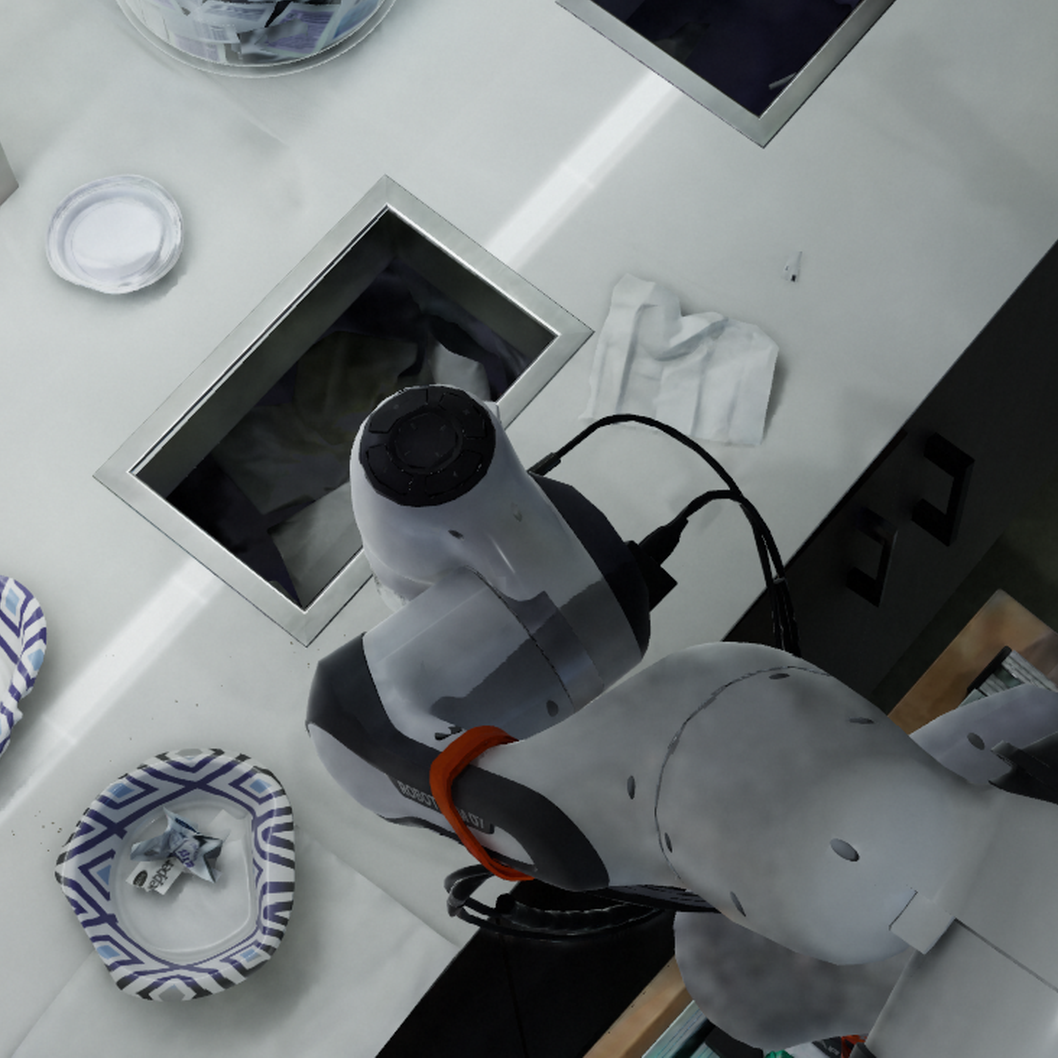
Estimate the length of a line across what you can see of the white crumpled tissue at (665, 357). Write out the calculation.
Physical size ~ 12.0 cm
Endpoints: (597, 345), (773, 378)
Size in the image = sqrt((773 - 597)**2 + (378 - 345)**2) = 179 px
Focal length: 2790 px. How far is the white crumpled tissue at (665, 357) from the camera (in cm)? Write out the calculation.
Depth = focal length * physical size / size in the image = 2790 * 12.0 / 179 = 187.0 cm
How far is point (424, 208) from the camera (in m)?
1.907
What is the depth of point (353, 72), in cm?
194.7
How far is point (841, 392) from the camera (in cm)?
186.6
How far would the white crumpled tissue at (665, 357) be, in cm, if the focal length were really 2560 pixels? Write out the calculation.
Depth = focal length * physical size / size in the image = 2560 * 12.0 / 179 = 171.6 cm
